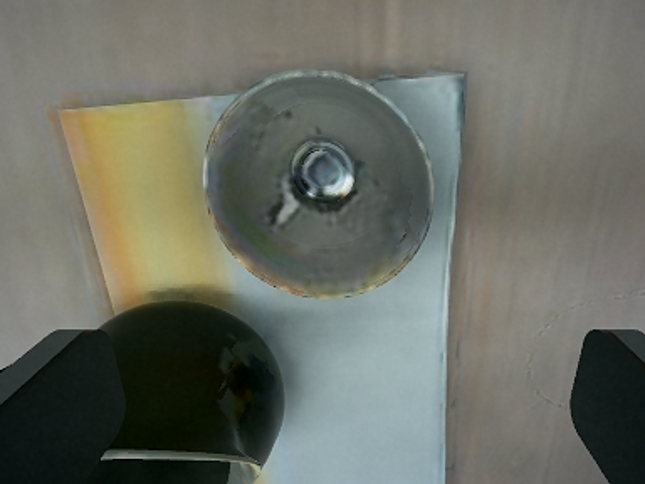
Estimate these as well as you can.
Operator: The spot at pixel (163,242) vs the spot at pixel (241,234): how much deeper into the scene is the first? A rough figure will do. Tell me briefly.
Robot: The gap is 3 cm.
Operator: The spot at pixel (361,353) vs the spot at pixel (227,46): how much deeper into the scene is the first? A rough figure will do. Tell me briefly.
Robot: The gap is 4 cm.
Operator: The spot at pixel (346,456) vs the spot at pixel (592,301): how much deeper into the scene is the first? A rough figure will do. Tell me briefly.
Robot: The gap is 4 cm.
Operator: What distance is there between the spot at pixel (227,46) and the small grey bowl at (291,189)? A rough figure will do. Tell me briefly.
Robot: It comes to 6 cm.
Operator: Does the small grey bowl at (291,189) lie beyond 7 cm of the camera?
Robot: Yes
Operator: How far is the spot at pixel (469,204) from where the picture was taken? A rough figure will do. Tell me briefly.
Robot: The spot at pixel (469,204) sits about 16 cm away.
